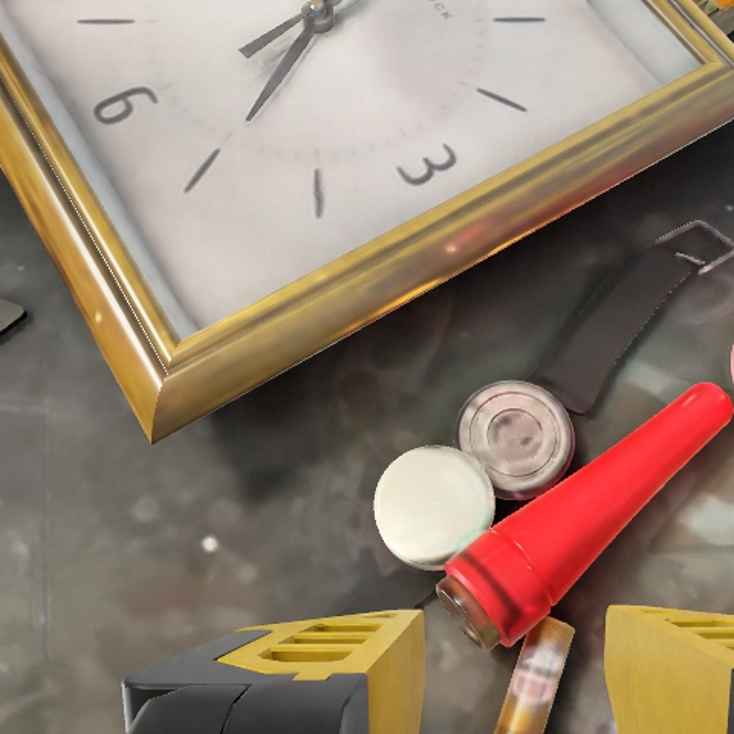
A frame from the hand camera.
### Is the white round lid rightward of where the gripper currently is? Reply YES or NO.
NO

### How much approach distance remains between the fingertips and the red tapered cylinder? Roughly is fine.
4 in

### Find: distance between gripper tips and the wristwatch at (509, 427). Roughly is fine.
5 in

